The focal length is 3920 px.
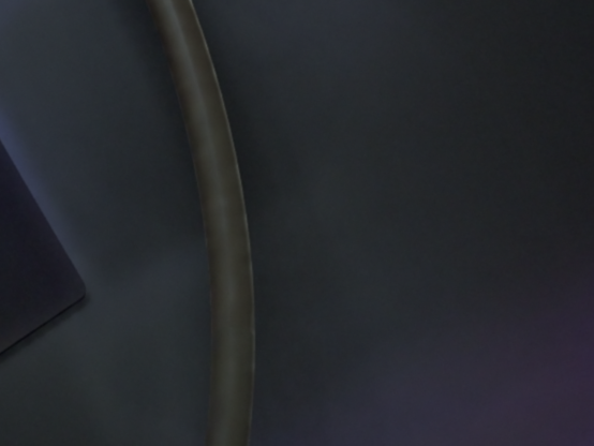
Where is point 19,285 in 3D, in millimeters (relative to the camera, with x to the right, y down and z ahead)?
(-39, 9, 557)

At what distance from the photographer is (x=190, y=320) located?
0.559m

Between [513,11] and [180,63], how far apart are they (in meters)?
0.070

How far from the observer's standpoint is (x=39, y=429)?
0.554 metres

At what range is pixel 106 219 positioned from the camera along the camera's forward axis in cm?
56.2

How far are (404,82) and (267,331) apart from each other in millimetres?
42

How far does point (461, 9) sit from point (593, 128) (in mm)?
26

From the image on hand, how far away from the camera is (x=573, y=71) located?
0.571 meters

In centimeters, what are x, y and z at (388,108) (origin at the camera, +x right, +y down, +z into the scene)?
(1.3, -1.7, 56.8)

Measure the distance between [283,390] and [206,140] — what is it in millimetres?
55

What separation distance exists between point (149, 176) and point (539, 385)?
6.3 cm

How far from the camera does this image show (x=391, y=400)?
22.00 inches

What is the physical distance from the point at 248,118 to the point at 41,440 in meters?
0.056

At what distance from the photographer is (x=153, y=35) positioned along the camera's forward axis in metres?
0.569

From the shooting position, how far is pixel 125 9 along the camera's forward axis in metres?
0.569

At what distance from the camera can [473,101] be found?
1.868 ft

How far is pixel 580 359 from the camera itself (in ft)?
1.844

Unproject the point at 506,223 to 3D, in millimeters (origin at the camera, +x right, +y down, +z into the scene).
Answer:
(30, 0, 566)
